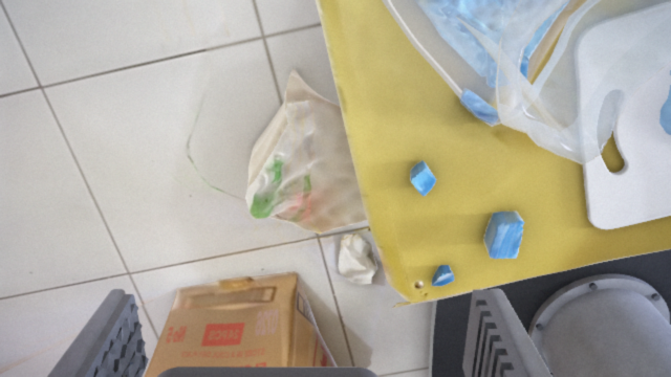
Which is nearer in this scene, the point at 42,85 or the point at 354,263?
the point at 42,85

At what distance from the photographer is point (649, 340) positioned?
26.92 inches

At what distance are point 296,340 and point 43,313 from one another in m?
0.442

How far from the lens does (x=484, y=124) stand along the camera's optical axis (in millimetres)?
474

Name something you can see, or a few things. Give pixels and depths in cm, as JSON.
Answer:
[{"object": "white crumpled tissue", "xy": [355, 260], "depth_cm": 80.2}, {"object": "blue wax chunk", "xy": [419, 173], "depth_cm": 46.8}]

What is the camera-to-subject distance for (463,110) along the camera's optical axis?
46.8 centimetres

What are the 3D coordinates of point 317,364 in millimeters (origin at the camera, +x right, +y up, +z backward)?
(-25, -241, -727)

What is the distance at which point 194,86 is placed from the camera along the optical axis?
0.703 m

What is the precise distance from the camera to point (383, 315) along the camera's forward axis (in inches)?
34.26

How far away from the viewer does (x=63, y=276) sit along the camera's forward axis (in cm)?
83.1

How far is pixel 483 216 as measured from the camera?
514 mm

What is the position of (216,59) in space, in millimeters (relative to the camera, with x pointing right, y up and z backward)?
(-154, 167, -688)

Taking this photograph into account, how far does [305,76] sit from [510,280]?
35.9 centimetres

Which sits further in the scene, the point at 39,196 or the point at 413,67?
the point at 39,196

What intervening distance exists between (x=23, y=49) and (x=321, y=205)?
1.412 feet

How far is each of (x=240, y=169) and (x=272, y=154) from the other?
198 millimetres

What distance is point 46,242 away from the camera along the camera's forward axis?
804mm

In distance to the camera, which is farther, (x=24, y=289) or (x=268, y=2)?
(x=24, y=289)
